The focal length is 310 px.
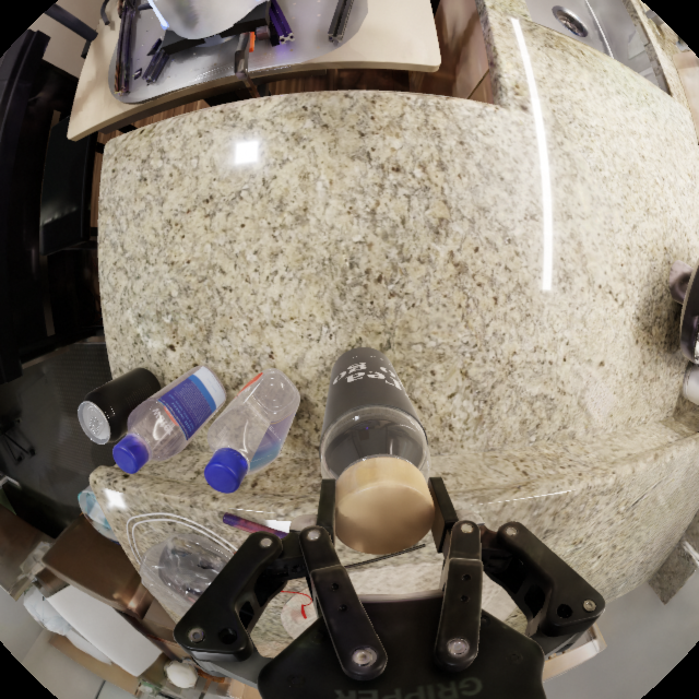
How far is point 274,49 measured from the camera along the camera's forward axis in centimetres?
30.4

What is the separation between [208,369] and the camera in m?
0.361

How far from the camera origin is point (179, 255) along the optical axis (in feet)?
1.121

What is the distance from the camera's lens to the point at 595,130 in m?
0.281

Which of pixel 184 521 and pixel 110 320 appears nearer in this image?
pixel 184 521

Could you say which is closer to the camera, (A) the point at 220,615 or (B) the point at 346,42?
(A) the point at 220,615

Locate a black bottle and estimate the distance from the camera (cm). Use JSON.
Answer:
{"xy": [355, 428], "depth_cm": 16.7}

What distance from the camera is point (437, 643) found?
56mm

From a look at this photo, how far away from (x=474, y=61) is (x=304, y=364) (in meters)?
0.620

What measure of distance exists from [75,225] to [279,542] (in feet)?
3.882

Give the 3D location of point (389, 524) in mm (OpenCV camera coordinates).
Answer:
(19, 82, 131)

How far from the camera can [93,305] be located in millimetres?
1276

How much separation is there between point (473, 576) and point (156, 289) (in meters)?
0.429

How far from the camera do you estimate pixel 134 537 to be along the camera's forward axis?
0.322m

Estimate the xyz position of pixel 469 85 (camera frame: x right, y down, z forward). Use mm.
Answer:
(232, -511, 424)

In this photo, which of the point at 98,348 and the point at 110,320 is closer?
the point at 110,320

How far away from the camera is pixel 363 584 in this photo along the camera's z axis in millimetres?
319

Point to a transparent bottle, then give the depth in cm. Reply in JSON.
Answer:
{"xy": [185, 400], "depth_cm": 28.9}

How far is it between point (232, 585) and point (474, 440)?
0.388 meters
